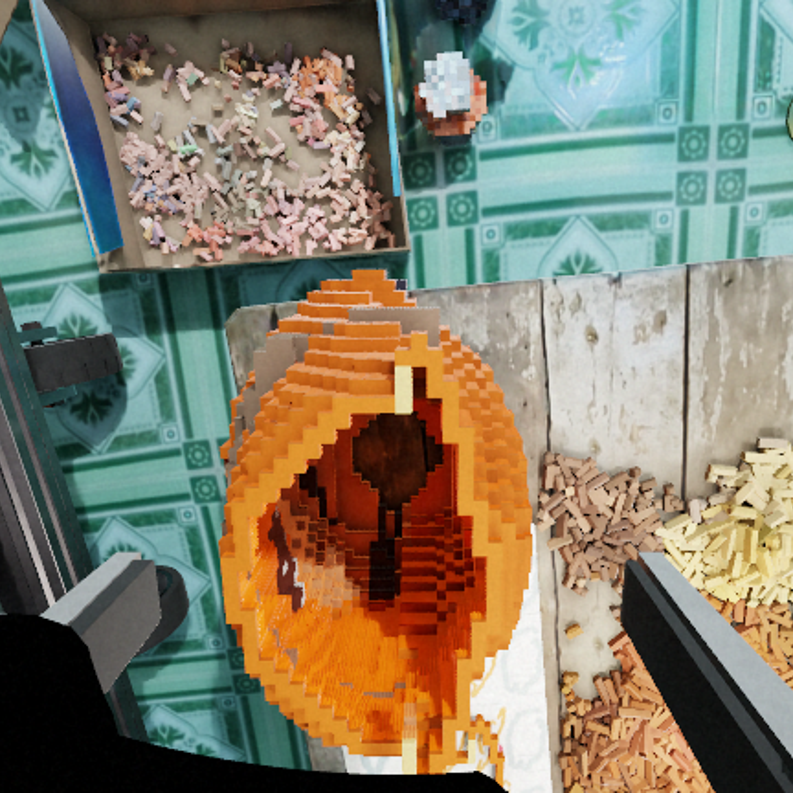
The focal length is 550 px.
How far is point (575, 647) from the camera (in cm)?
44.1
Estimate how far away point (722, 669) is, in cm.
7.0
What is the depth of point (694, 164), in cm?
64.1
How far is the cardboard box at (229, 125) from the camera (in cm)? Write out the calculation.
True size ≈ 34.0 cm
Edge pixels: (62, 139), (394, 112)
Size in the image = √((394 - 62)² + (139 - 112)²) = 333 px
Distance = focal length × true size / size in the image = 550 × 34.0 / 333 = 56.2 cm
